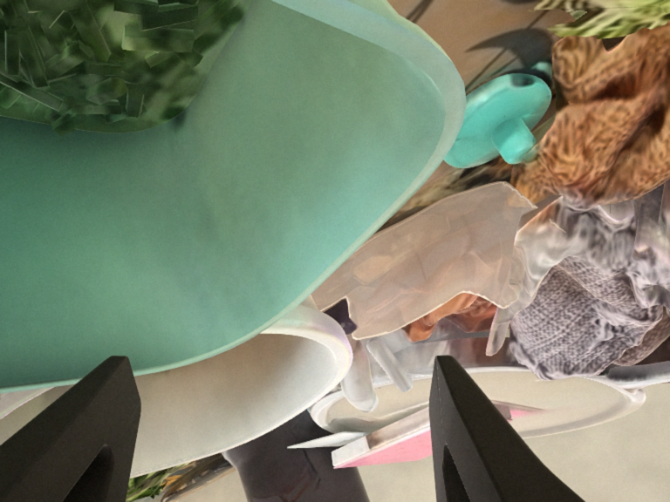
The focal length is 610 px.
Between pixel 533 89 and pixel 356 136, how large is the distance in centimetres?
20.7

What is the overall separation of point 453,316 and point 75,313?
13.47 inches

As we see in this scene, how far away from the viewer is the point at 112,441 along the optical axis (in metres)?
0.10

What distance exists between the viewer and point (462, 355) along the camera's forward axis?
44.1 centimetres

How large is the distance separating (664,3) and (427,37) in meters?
0.19

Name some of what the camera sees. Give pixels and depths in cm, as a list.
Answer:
- pink notebook (393,437): 56.1 cm
- teal lid (511,105): 31.2 cm

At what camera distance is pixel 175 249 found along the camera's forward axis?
0.17 metres

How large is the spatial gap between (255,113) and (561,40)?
20.0 centimetres

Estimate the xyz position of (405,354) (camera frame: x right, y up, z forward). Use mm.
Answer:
(53, -78, 457)

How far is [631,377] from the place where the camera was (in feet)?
1.46

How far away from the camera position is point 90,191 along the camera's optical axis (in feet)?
0.56

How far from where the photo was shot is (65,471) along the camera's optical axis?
0.272 feet

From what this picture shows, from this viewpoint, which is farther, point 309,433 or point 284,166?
point 309,433

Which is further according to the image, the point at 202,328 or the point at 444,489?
the point at 202,328

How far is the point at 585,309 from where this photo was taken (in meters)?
0.38

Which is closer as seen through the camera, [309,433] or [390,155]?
[390,155]

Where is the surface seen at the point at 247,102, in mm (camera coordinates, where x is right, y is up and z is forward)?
(-23, 40, 162)

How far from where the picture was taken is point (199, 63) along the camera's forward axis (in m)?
0.16
